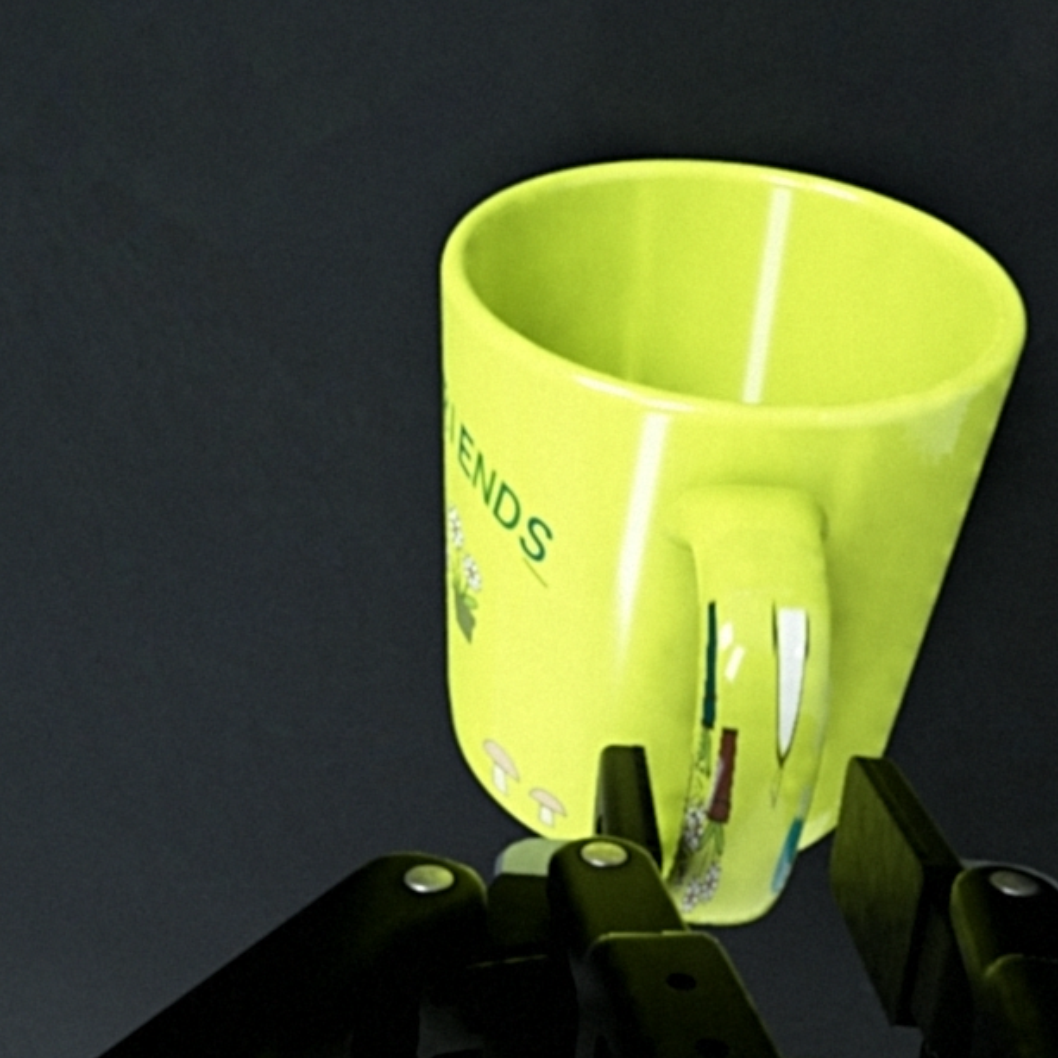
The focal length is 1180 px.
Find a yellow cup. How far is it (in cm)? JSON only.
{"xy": [796, 378], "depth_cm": 22.5}
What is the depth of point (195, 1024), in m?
0.10
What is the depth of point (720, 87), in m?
0.20
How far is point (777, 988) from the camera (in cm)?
38.2
